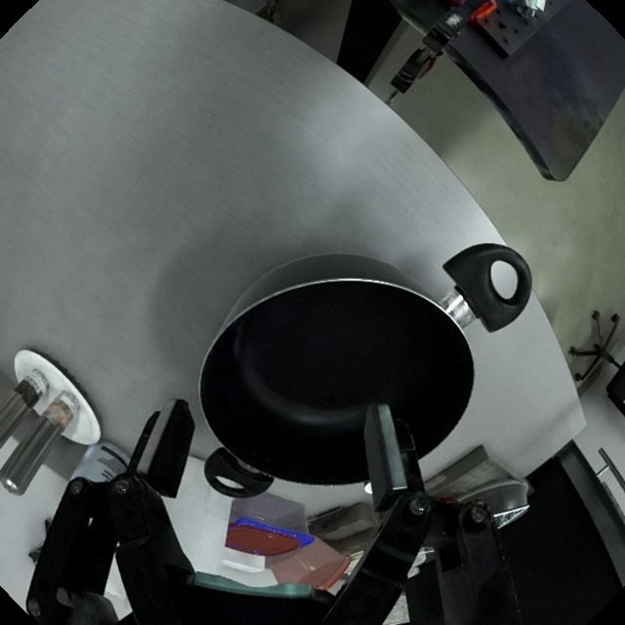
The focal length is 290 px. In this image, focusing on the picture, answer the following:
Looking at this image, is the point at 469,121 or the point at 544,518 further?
the point at 469,121

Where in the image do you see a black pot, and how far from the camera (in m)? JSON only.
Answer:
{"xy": [269, 421], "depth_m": 0.335}

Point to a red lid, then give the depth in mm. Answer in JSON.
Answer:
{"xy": [260, 536], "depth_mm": 411}

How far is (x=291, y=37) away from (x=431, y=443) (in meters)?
0.433

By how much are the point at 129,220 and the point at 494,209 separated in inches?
55.34

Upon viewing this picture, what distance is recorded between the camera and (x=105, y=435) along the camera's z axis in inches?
16.32

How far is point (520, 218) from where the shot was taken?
1.107m

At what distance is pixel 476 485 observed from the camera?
1.634ft

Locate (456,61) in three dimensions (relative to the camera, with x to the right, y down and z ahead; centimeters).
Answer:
(13.0, -22.8, 16.3)

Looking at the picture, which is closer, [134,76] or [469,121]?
[134,76]

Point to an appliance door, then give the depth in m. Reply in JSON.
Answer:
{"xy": [571, 456], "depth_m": 0.481}

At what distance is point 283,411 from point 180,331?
6.48 inches

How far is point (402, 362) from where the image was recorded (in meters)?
0.334

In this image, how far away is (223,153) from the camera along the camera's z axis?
0.761 feet

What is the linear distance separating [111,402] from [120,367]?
0.095 metres

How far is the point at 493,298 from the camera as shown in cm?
18.3

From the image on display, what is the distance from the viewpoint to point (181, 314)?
30.5 cm

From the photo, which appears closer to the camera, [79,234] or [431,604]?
[79,234]

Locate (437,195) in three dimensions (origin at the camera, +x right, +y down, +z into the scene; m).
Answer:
(0.125, -0.117, 0.250)

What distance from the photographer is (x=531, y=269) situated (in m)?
1.223
